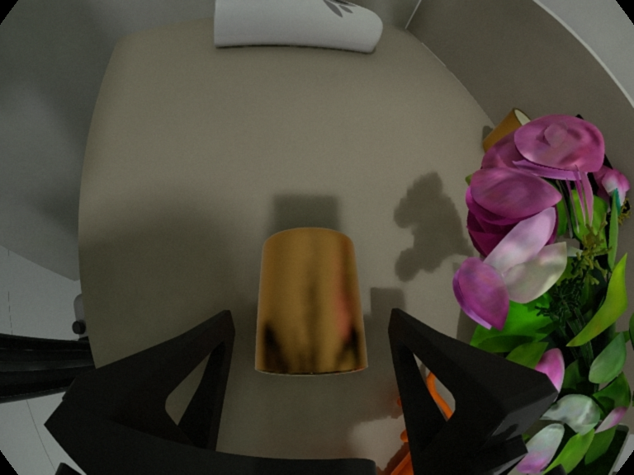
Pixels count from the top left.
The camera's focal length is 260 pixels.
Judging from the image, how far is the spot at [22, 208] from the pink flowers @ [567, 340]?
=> Around 91 centimeters
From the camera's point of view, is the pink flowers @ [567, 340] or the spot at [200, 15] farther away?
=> The spot at [200, 15]
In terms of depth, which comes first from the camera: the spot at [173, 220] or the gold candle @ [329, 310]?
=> The gold candle @ [329, 310]
